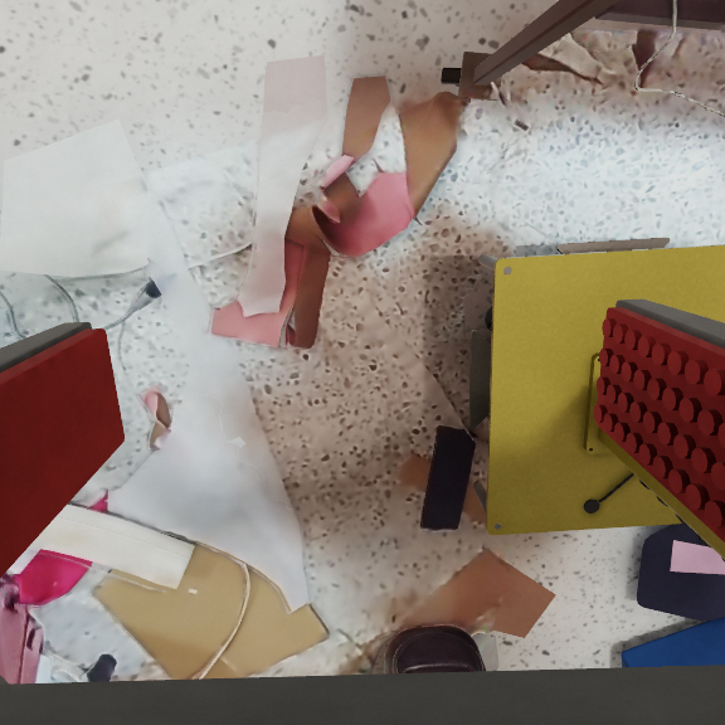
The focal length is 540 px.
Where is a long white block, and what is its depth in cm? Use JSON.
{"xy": [159, 560], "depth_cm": 125.2}
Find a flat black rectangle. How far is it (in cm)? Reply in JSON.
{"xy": [447, 496], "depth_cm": 127.9}
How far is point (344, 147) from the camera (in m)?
1.030
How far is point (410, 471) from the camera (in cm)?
126.4
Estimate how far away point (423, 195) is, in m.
1.057
